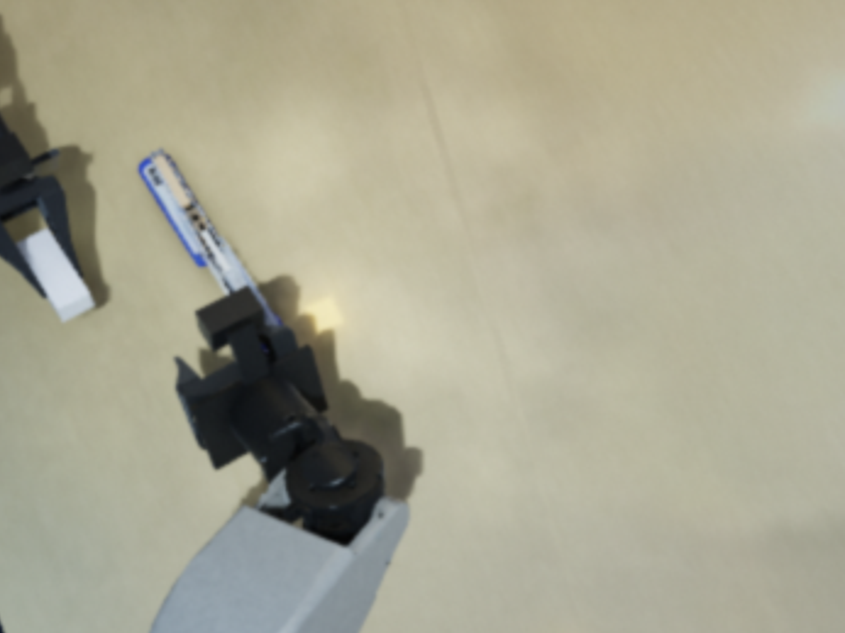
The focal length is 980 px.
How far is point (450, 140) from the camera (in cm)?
102.2
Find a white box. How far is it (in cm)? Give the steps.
Position in the image: (45, 260)
Opposite edges: (30, 237), (79, 312)
Size in pixels = √((79 − 30)² + (312 − 237)²) = 90 px
True size ≈ 7.8 cm
Distance from the camera = focal length × true size ÷ size in pixels = 980 × 7.8 ÷ 90 = 84.9 cm
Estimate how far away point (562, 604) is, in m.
0.89
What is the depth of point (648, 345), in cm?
98.2
